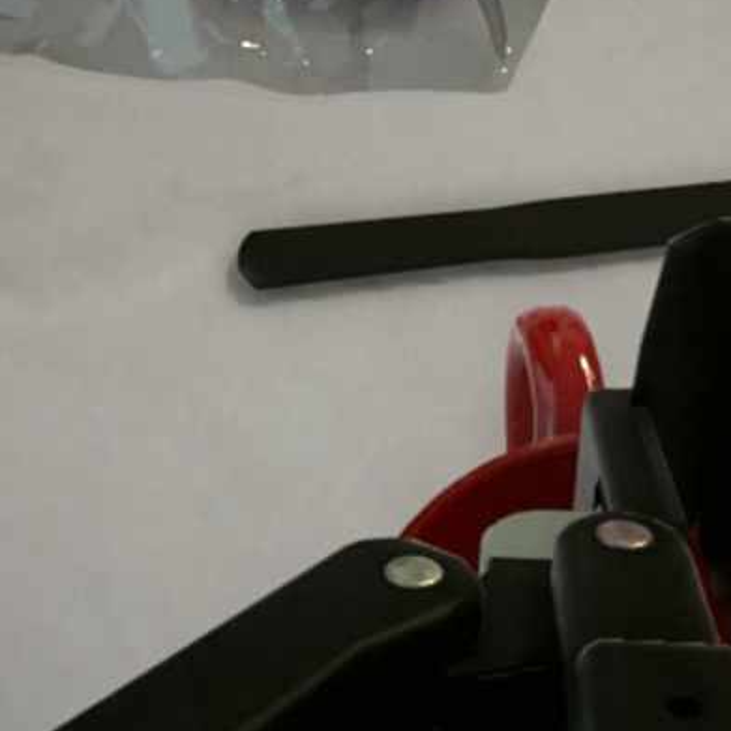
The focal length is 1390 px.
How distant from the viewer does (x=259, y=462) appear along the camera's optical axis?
1.100ft

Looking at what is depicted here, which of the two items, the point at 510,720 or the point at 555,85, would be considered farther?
the point at 555,85

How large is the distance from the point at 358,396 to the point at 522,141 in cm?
8.3

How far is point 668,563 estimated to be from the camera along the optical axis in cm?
11.6

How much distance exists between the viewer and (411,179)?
0.361m

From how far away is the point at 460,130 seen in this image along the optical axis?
36.6 centimetres

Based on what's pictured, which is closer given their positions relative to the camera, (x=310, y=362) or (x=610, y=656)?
(x=610, y=656)

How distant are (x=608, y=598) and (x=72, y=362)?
25.2cm

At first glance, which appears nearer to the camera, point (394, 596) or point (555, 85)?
point (394, 596)

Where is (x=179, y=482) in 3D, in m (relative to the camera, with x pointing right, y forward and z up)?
(-0.044, 0.334, -0.028)

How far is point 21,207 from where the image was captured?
1.180 feet

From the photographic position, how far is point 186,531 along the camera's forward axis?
0.330 metres

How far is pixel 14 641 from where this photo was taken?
0.321 m

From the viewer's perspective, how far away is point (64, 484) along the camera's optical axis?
33.4 cm

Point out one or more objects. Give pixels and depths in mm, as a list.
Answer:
- black plastic knife (587, 214): 354 mm

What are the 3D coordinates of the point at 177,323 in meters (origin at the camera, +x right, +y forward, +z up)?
(-0.047, 0.348, 0.011)

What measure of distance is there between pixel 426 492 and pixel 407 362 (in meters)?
0.033

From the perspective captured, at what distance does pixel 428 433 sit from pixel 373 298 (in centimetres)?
3.8
